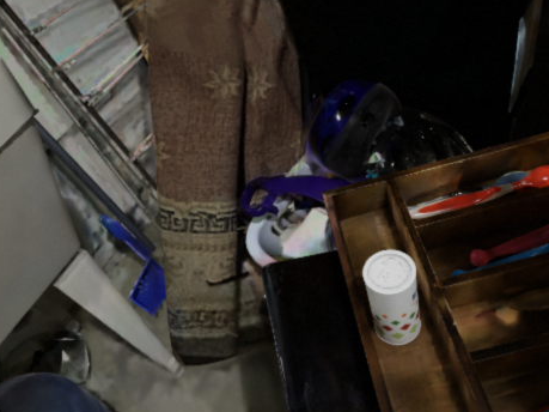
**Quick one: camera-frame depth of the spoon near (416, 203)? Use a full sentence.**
Looking through the camera, the spoon near (416, 203) is about 0.543 m away.

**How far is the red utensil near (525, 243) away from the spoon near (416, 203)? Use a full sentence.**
Between the red utensil near (525, 243) and the spoon near (416, 203), the distance is 0.118 m.

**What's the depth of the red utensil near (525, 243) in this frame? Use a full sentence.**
From the lens, the red utensil near (525, 243) is about 0.472 m away.

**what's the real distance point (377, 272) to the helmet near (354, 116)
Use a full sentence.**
Point (377, 272) and the helmet near (354, 116) sit about 0.592 m from each other.

